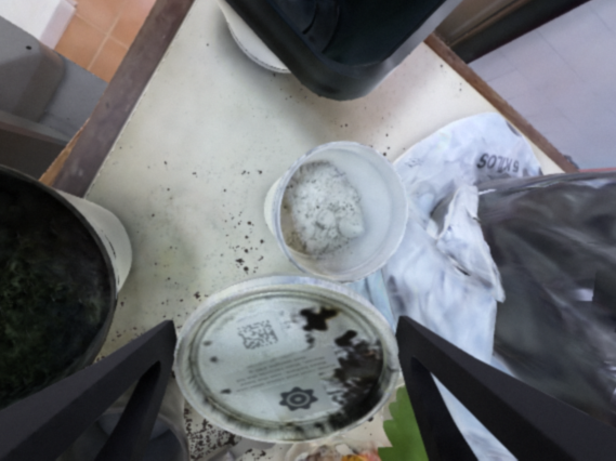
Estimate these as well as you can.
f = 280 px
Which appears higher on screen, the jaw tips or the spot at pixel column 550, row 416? the jaw tips
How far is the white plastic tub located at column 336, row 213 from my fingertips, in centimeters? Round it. approx. 14 cm
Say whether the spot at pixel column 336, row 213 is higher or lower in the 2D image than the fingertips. higher
